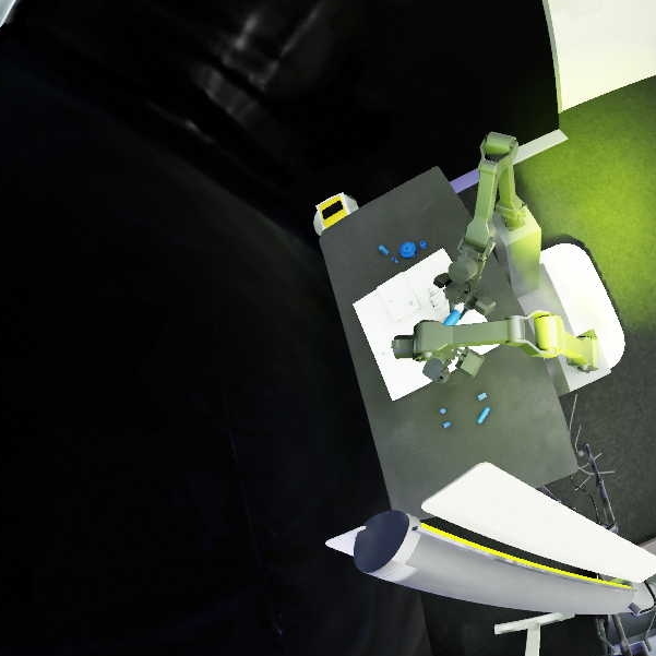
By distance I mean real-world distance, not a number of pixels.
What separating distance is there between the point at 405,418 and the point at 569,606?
0.875 meters

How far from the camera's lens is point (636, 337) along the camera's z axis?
1.230 m

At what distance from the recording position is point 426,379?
3.291 ft

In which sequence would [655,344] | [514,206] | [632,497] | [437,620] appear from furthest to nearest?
[437,620]
[655,344]
[632,497]
[514,206]

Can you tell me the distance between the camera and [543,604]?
14.0cm

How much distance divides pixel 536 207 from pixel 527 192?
5.06 inches

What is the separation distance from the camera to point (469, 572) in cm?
13.1

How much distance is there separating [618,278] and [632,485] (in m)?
1.112

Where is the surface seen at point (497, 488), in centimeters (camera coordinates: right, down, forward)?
(7.5, 7.0, 12.2)

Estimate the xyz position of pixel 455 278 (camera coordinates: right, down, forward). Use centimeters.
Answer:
(31.3, -12.1, 77.2)

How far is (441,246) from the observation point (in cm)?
108.3

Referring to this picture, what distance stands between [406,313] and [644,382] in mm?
1424

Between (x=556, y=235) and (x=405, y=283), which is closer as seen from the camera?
(x=405, y=283)

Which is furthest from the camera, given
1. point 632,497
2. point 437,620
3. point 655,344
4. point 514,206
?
point 437,620

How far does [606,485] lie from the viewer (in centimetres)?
115.0

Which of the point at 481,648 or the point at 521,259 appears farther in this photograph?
the point at 481,648

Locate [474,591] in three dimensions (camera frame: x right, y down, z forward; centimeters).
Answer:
(8.2, 14.5, 13.2)

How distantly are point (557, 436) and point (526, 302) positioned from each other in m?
0.813

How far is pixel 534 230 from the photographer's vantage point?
0.911 metres

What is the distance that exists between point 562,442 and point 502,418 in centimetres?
19.9

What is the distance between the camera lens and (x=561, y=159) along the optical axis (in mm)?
1629

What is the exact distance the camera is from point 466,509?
0.131 meters

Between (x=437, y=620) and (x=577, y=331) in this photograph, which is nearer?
(x=577, y=331)
